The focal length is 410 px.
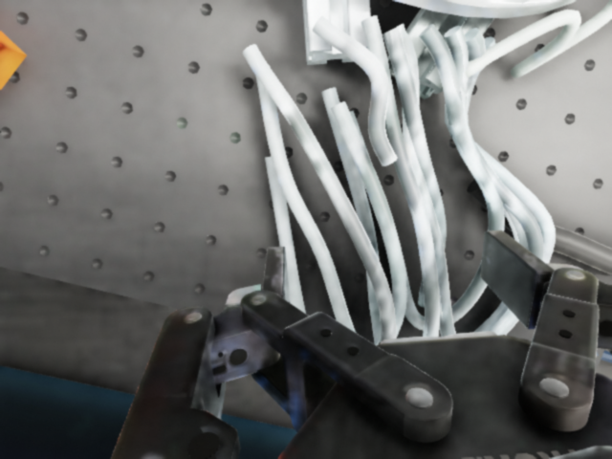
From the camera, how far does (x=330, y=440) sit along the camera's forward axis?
7.6cm

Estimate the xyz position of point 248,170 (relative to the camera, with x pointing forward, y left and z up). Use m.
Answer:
(0.195, 0.028, 0.028)

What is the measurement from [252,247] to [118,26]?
0.116m

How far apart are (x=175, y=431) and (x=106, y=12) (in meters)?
0.180

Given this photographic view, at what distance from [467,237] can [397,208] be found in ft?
0.127

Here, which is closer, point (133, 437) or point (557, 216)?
point (133, 437)

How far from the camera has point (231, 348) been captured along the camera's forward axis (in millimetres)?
116

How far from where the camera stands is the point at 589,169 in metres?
0.201

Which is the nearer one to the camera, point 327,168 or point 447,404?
point 447,404

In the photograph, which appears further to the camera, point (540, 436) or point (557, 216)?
point (557, 216)

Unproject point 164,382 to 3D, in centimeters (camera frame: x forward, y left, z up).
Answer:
(9.0, 3.1, -3.4)

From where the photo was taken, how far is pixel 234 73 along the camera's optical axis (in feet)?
0.613

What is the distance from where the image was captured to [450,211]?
0.202 meters

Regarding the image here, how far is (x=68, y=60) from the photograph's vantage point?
0.601 feet

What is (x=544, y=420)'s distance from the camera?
7.5 centimetres

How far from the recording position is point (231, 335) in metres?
0.115

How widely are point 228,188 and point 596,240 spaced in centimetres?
18.7
